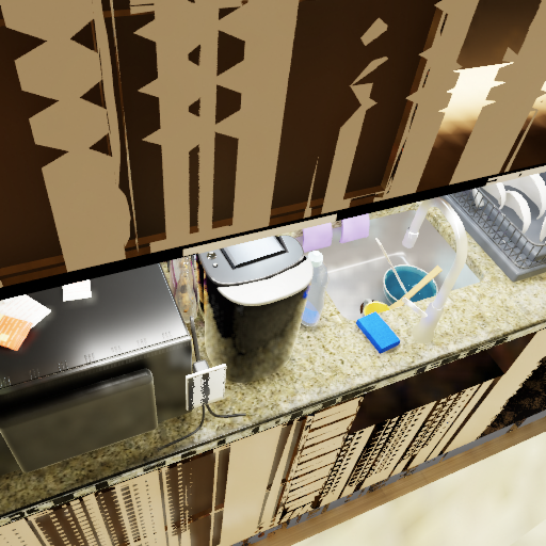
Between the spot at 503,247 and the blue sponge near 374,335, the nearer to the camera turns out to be the blue sponge near 374,335.
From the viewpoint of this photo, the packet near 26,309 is 99.9 cm away.
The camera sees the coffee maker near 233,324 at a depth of 111.0 cm.
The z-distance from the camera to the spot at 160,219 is 68.2 cm.
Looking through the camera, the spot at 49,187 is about 57.2 cm away.
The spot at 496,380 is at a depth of 173.5 cm.
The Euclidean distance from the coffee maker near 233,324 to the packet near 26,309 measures 37.8 cm.
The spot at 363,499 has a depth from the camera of 205.5 cm.
